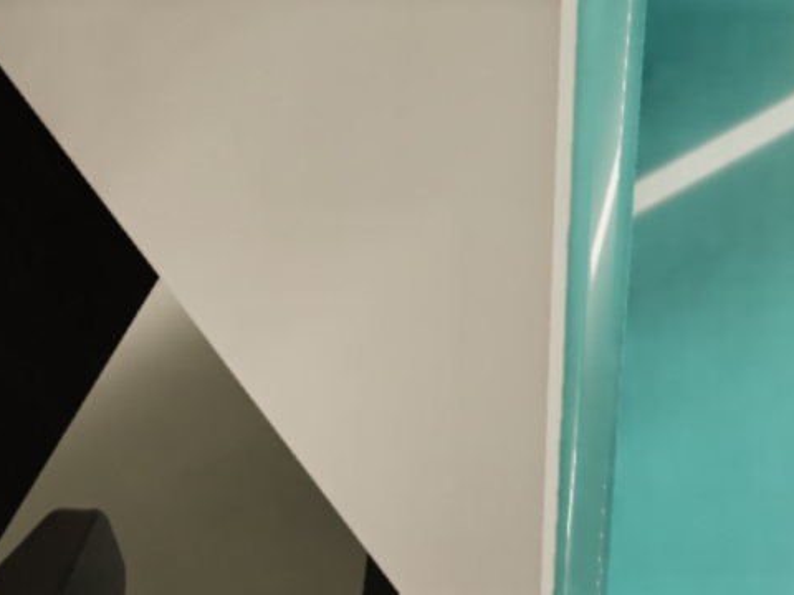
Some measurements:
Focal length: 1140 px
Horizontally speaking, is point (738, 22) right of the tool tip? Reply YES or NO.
YES
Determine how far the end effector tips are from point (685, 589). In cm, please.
10.2 centimeters
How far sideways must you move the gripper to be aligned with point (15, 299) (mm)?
170 millimeters left
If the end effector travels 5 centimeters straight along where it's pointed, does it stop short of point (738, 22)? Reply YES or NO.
YES
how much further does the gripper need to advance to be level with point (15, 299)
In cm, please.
21.9 centimeters
